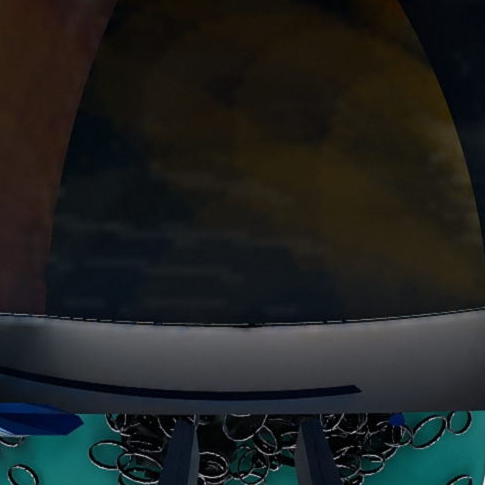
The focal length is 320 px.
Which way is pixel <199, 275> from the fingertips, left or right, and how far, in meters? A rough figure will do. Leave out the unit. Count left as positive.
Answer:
+0.02
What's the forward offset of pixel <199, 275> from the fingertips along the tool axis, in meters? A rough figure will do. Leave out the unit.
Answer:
0.05
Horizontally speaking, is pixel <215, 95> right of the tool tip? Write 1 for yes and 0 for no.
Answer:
0
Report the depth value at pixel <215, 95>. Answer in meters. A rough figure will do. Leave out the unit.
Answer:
0.16
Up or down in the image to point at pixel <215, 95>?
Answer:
up
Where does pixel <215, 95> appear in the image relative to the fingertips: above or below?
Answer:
above
